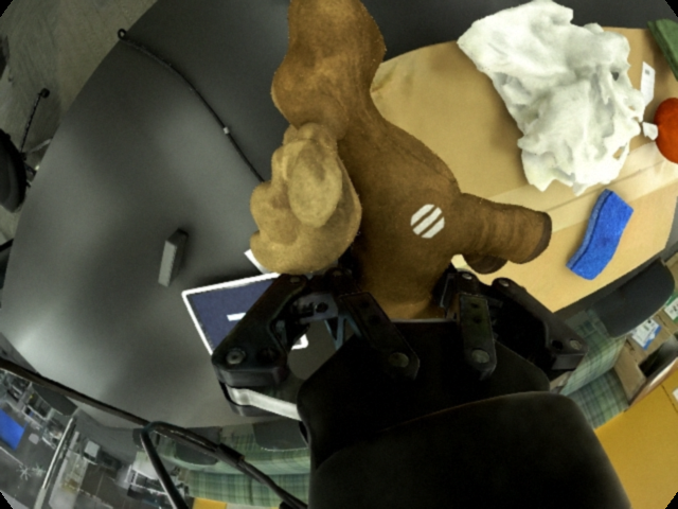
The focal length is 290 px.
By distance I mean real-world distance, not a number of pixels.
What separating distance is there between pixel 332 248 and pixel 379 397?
5.6 centimetres

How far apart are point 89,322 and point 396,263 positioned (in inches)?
46.04

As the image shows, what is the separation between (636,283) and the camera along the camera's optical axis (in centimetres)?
68.1

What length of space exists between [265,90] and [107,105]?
0.356 metres

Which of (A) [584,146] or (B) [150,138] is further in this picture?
(B) [150,138]

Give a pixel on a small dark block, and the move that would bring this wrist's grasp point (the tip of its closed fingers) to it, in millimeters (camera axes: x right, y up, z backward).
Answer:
(168, 266), offset (-393, -26, -361)

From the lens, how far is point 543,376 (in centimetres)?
7.2

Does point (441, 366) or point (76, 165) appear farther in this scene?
point (76, 165)

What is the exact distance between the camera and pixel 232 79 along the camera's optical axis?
397 millimetres

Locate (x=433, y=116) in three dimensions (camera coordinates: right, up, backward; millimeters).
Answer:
(75, 110, -200)

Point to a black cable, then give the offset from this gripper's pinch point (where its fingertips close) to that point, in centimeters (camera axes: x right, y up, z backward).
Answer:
(212, 112), offset (-25.1, 24.7, -24.9)

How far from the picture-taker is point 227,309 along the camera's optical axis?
602 mm

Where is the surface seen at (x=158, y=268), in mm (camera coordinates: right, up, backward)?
(-449, -36, -611)

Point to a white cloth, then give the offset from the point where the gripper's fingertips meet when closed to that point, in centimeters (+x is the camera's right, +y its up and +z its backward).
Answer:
(557, 75), offset (13.9, 13.8, 3.0)

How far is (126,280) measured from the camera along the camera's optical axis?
0.635 meters

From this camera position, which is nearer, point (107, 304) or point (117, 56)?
point (117, 56)

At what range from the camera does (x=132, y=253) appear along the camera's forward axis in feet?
1.928

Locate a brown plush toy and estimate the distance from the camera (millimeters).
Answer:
(389, 210), 115 millimeters

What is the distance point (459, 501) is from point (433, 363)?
0.188ft

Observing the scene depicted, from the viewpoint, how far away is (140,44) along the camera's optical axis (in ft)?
1.105

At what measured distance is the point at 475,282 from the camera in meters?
0.121
